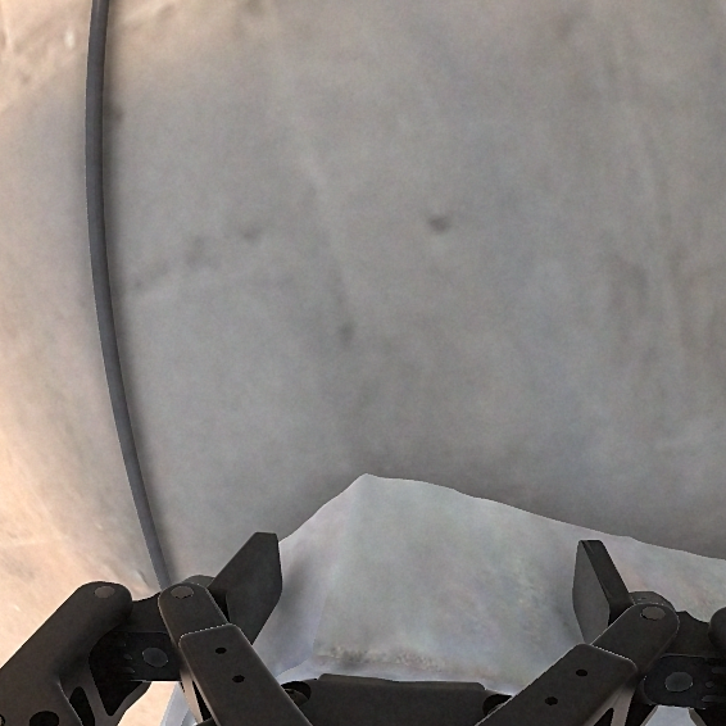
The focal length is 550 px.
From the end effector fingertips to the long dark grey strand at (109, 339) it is 14.9 centimeters.
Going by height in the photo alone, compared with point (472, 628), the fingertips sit higher.
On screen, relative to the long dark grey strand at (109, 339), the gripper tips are lower.
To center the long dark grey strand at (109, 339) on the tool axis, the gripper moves 13.1 centimeters to the left and 6.3 centimeters up.
